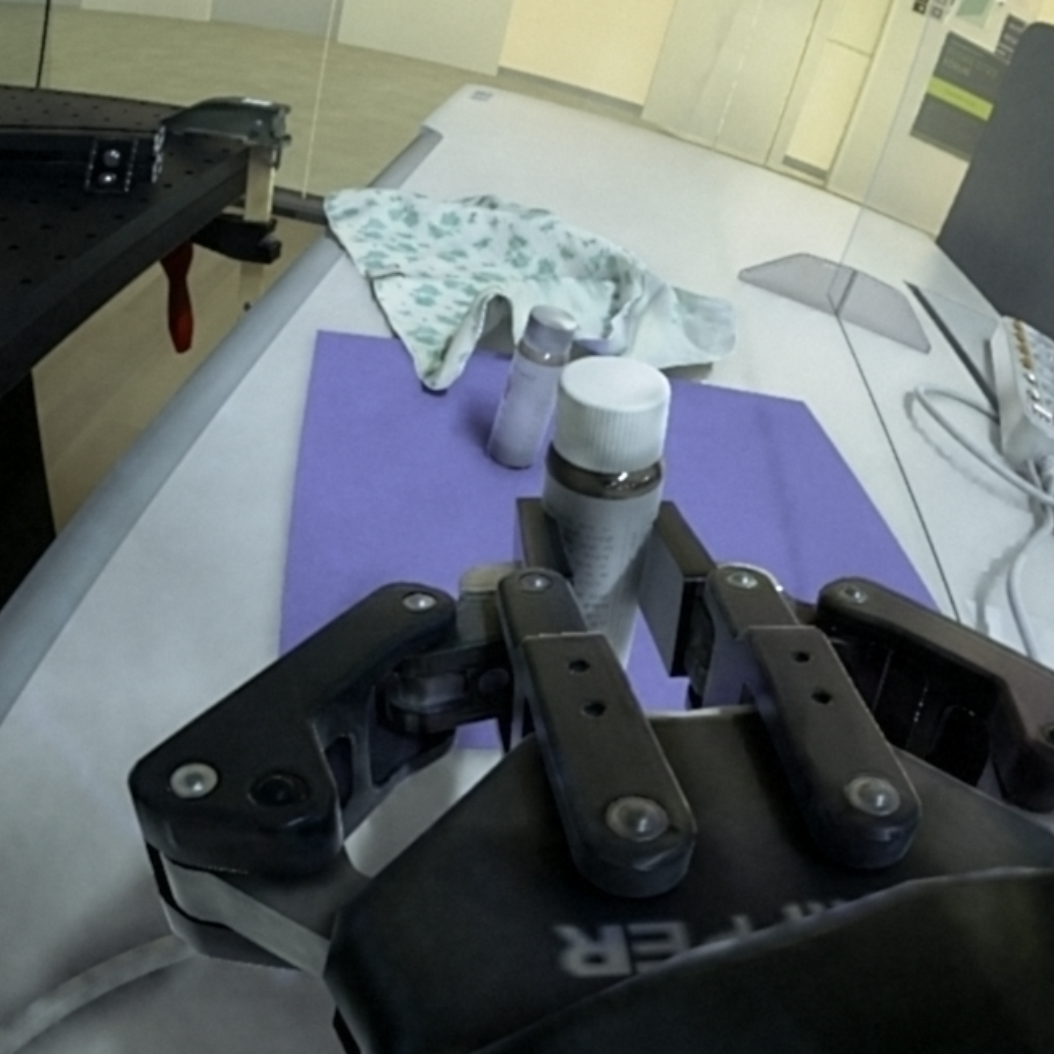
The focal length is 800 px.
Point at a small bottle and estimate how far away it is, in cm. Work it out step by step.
Position in the image: (536, 373)
Endpoints: (505, 467), (557, 306)
Size in the image = √((557 - 505)² + (467 - 306)²) = 169 px
Real size ≈ 7.9 cm
Depth = focal length · real size / size in the image = 800 · 7.9 / 169 = 37.4 cm
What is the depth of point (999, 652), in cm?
9.9
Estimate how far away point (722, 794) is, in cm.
8.0
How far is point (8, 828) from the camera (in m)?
0.20
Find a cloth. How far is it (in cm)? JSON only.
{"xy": [462, 288], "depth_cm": 52.0}
